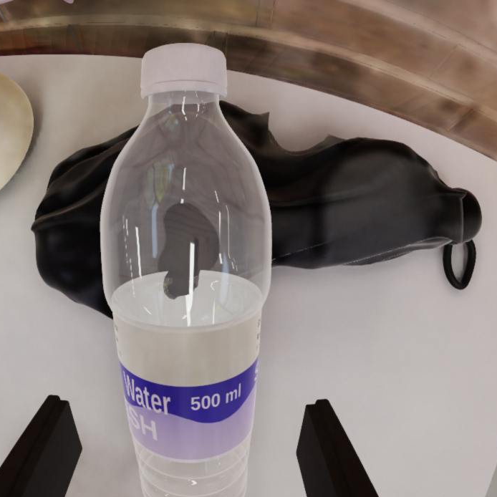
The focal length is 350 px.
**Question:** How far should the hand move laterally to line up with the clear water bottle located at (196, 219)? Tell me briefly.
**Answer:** Estimate: 0.4 cm right.

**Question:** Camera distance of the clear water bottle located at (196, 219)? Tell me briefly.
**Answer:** Around 10.1 cm.

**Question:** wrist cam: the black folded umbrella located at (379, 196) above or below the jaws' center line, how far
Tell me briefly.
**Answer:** Go 6.3 cm up.

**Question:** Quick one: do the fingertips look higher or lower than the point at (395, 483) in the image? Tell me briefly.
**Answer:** In the image, the fingertips appear higher than the point at (395, 483).

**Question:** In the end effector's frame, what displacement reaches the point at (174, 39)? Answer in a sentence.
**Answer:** The point at (174, 39) is 2.3 cm left, 18.3 cm up and 22.6 cm forward.

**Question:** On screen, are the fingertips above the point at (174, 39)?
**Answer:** No.

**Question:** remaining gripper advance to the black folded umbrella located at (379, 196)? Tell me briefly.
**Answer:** Something like 8.8 cm.

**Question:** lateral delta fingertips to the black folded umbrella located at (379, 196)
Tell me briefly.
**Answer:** From here, 9.4 cm right.

